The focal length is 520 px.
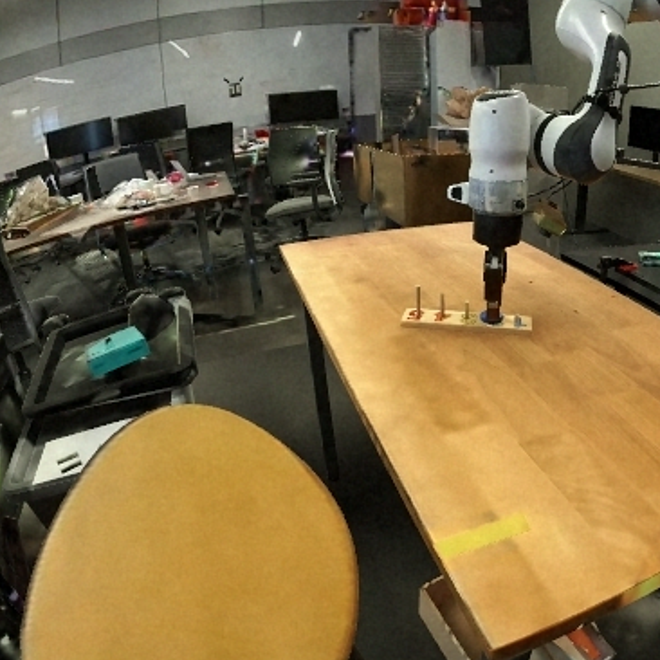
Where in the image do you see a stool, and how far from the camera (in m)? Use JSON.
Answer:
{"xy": [256, 567], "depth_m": 0.400}

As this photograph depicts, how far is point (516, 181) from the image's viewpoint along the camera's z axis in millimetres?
683

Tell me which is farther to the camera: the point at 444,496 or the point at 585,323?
the point at 585,323

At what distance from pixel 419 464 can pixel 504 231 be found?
1.237 feet

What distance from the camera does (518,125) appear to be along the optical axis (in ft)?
2.124

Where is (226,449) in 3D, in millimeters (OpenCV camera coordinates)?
(-111, 122, 525)

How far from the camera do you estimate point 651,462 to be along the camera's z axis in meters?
0.480

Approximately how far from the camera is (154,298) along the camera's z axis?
5.536 feet

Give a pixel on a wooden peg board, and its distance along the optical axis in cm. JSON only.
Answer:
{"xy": [440, 318], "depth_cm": 84.1}

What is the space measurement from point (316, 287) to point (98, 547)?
71.8 cm

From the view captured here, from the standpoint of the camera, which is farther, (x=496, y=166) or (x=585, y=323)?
(x=585, y=323)

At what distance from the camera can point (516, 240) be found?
730mm

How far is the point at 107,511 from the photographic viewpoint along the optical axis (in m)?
0.468

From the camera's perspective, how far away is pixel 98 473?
50.6 cm

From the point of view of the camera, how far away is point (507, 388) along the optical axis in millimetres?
651

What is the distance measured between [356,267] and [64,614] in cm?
92.4

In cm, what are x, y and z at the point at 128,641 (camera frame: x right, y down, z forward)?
(-16.8, 23.2, 33.3)

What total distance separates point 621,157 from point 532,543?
1.333 metres

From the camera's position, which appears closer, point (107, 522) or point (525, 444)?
point (107, 522)
